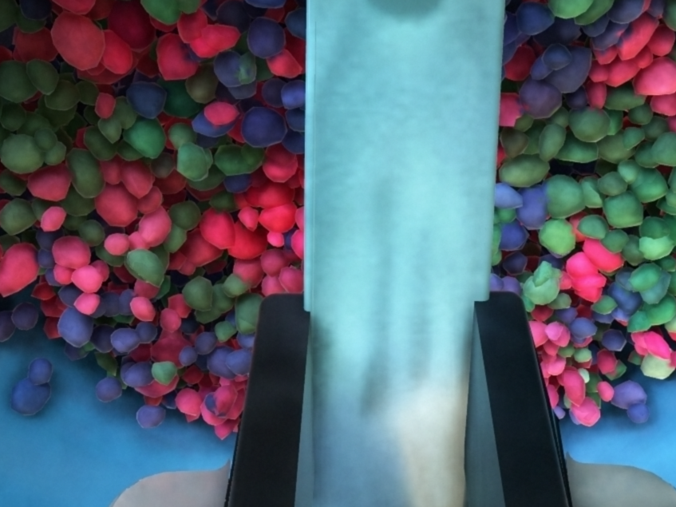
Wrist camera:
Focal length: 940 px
Work out how far point x=501, y=362 is from the camera's viewpoint. In mm, please.
103
How far do you reckon point x=285, y=329 is from point x=350, y=318? In mm, please.
8
Estimate depth: point x=436, y=35. In mm, please.
101
closest to cam between point x=350, y=318 and point x=669, y=326?
point x=350, y=318
Is point x=108, y=106 nearer to the camera than point x=374, y=149, or the other way round?
point x=374, y=149
Give me the range from the camera to point x=285, y=329. In mm, please.
109
